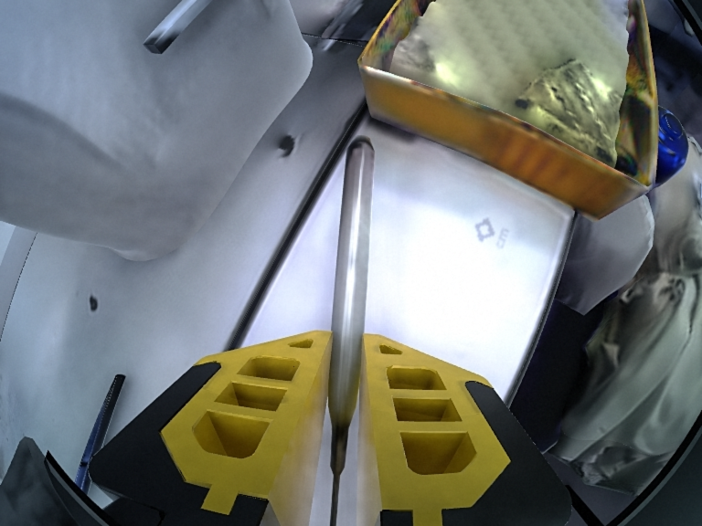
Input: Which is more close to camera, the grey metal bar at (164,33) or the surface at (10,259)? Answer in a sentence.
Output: I'd say the grey metal bar at (164,33).
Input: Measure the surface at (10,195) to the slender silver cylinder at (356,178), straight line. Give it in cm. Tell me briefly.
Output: Around 10.8 centimetres.
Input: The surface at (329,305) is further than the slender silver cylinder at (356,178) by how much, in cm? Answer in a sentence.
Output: The surface at (329,305) is farther by 3.3 centimetres.
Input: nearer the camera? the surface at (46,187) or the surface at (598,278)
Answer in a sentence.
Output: The surface at (46,187) is closer.
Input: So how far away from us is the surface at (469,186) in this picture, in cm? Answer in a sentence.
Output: I'd say 14.1 centimetres.
